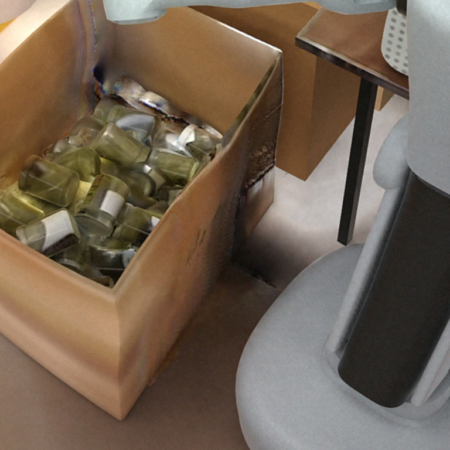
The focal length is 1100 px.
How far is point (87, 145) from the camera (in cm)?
259.4
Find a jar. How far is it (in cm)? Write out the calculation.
Position in the image: (99, 220)
Endpoints: (89, 231), (116, 177)
Size in the image = √((116 - 89)² + (231 - 177)²) = 60 px
Actual size ≈ 13.6 cm
Distance = focal length × actual size / size in the image = 1100 × 13.6 / 60 = 249.3 cm
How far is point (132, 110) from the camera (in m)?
2.62
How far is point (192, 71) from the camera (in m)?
2.51
